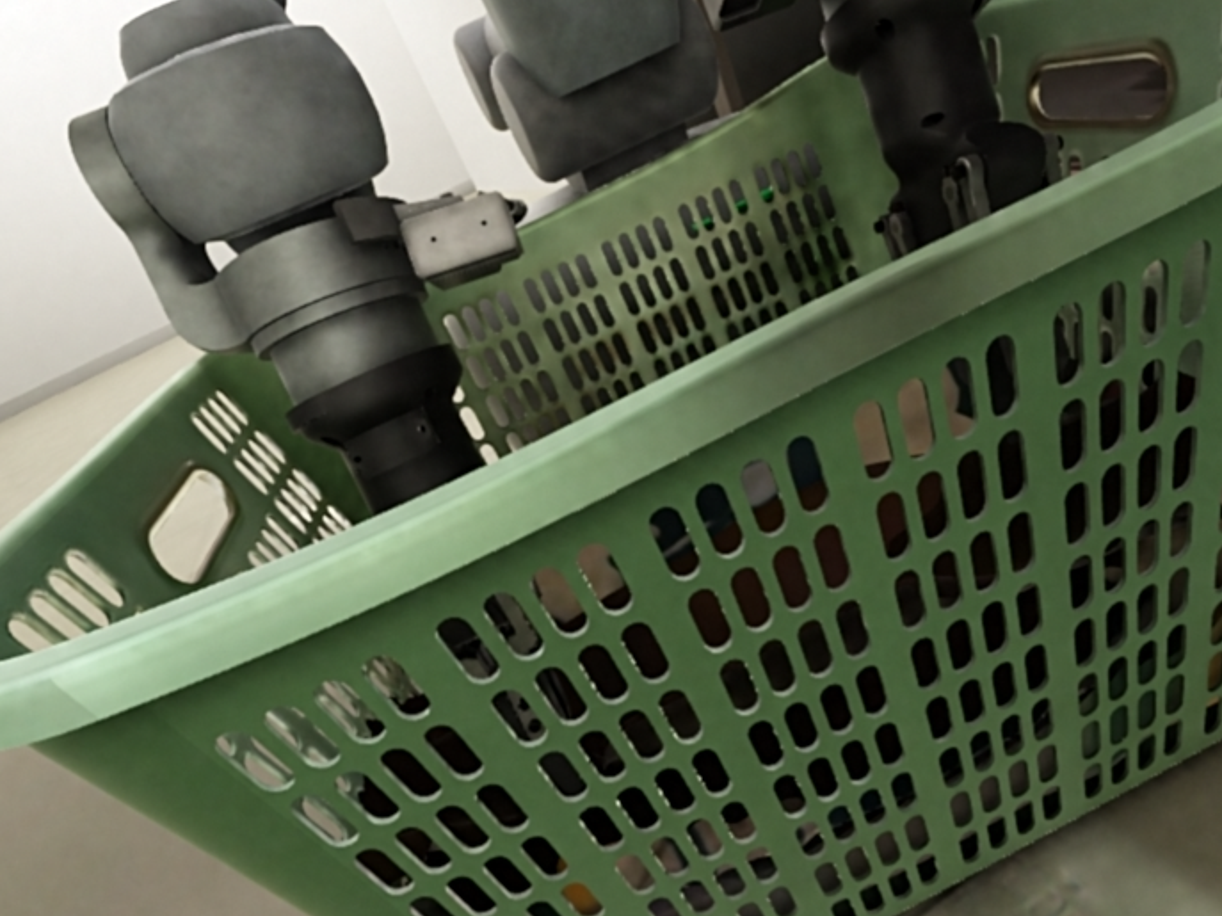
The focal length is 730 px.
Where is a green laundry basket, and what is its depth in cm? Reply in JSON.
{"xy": [326, 600], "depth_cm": 17.0}
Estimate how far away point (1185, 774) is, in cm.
35.2
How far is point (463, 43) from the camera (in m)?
0.988
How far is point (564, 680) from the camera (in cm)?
40.9
